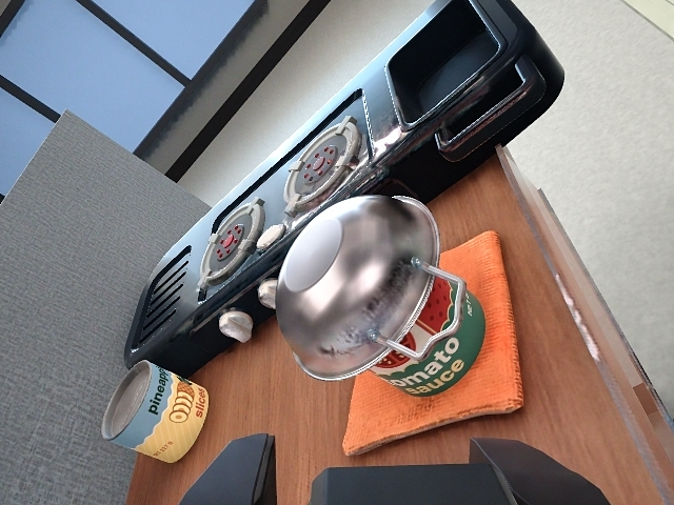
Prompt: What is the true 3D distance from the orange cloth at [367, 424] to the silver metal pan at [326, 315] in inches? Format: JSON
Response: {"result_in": 3.9}

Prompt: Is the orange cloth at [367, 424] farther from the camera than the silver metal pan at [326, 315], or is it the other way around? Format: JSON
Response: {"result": "orange cloth"}

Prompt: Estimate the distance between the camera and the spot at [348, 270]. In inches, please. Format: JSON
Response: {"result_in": 8.8}

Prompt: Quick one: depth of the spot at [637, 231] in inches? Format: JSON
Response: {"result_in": 40.5}

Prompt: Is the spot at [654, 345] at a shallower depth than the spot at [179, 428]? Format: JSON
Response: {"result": false}

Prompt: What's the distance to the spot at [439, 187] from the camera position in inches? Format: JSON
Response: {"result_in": 14.3}

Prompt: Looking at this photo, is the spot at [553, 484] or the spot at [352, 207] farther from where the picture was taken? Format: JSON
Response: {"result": "spot at [352, 207]"}

